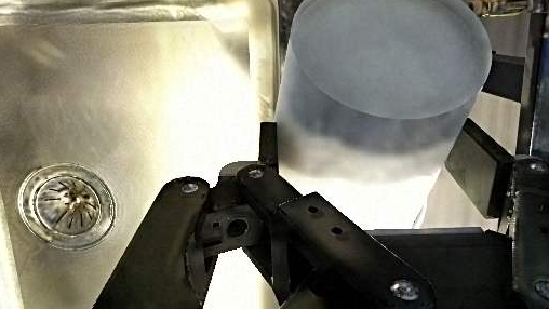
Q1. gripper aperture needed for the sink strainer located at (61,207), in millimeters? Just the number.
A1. 83

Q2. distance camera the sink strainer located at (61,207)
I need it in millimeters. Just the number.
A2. 550

